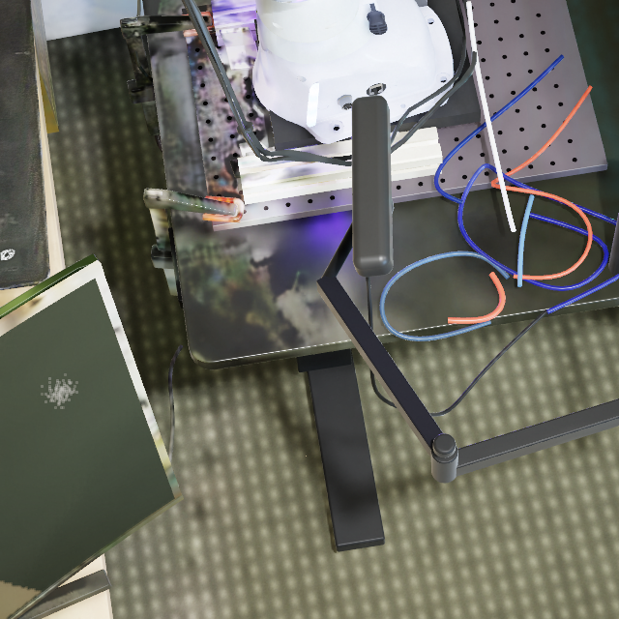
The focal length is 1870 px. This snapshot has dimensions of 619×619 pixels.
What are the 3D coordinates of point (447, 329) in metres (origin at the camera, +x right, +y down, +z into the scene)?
(0.150, 0.022, 2.033)

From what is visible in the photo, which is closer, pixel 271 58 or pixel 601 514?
pixel 271 58

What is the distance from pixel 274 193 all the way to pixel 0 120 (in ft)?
1.090

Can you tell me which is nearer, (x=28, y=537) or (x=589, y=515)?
(x=28, y=537)

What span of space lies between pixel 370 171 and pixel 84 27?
155.4cm

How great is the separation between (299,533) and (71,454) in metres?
1.115

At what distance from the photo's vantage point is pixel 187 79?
218.7 centimetres

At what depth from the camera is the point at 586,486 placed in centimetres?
270.4

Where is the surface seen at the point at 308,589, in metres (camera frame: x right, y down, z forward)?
(-0.002, 0.399, 2.663)

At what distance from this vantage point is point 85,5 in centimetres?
305.0

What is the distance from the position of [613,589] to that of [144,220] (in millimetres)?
928

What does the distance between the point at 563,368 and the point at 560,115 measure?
0.741 meters

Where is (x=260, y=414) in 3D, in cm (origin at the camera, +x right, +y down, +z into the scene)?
(-7.3, 15.7, 278.9)

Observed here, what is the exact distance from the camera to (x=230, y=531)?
8.890 feet

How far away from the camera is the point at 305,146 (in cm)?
207.6

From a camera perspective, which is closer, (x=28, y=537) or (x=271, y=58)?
(x=28, y=537)

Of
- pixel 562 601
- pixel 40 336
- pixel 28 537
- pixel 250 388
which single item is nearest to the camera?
pixel 40 336

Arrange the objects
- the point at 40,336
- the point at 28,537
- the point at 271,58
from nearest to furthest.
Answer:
1. the point at 40,336
2. the point at 28,537
3. the point at 271,58

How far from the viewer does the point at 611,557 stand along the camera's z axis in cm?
265.4

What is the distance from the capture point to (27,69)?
2.171 metres

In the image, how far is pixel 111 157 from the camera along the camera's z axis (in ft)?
9.863

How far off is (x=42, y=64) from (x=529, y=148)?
60.8cm

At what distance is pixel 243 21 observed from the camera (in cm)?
215.2
